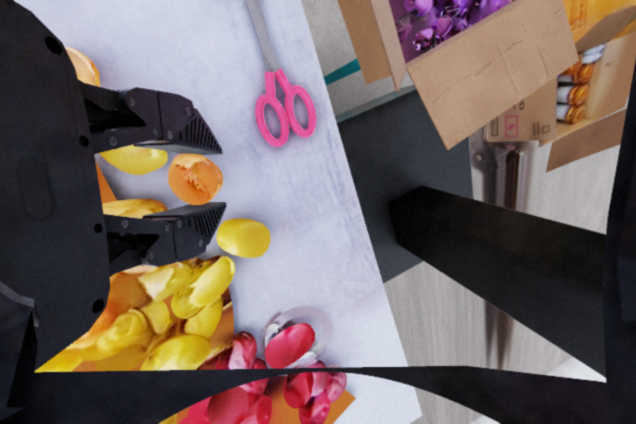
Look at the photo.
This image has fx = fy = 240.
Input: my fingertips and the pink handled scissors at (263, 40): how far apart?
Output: 12.9 cm
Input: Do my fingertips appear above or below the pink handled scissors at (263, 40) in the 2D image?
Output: below
